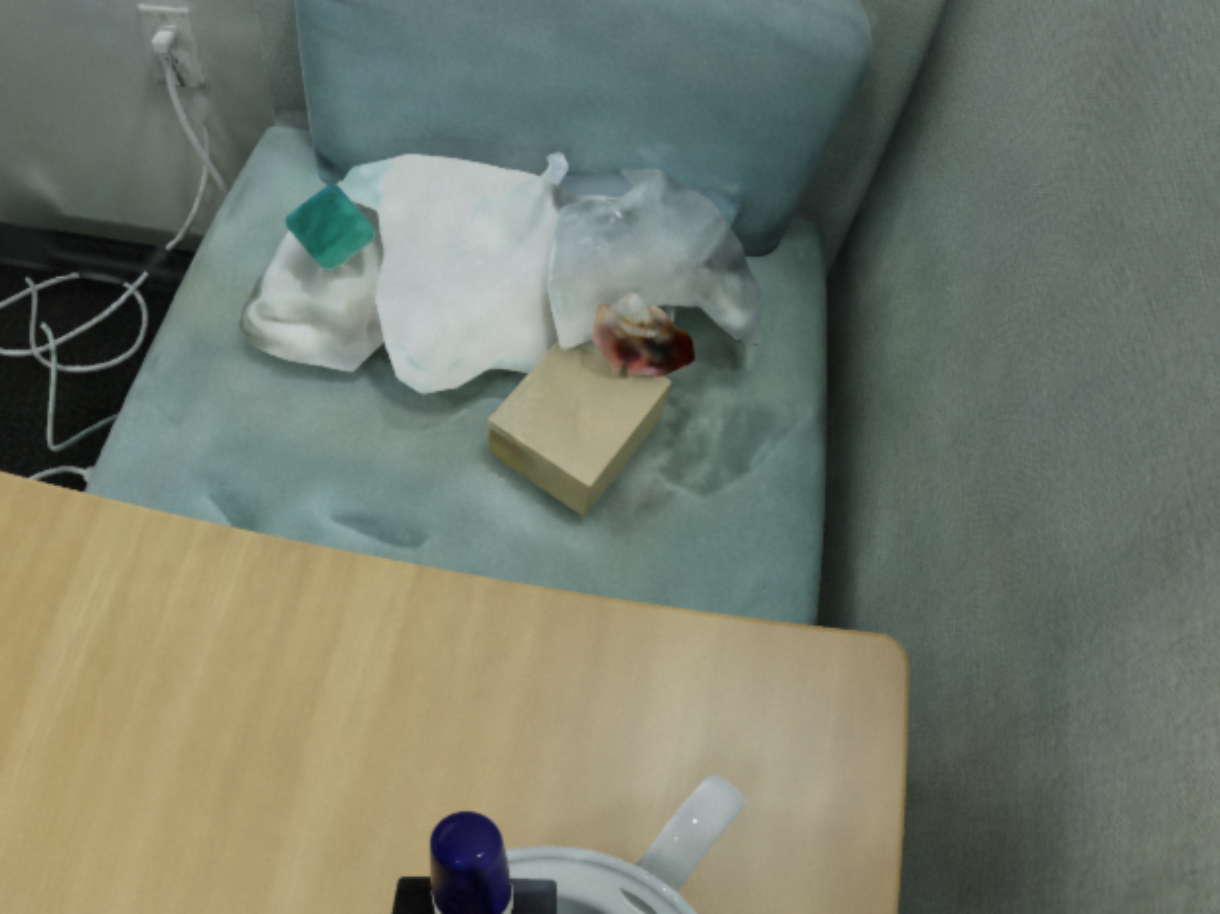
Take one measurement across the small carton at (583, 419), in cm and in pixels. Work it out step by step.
Actual size ≈ 10.3 cm
Edges: (527, 376), (631, 455)
Size in the image = √((631 − 527)² + (455 − 376)²) = 131 px
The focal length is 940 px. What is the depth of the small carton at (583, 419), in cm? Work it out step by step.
Distance = focal length × actual size / size in the image = 940 × 10.3 / 131 = 73.9 cm
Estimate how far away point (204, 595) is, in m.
0.374
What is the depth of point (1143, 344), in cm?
37.0
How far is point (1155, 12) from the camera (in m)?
0.378
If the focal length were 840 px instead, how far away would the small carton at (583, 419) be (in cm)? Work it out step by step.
Distance = focal length × actual size / size in the image = 840 × 10.3 / 131 = 66.0 cm
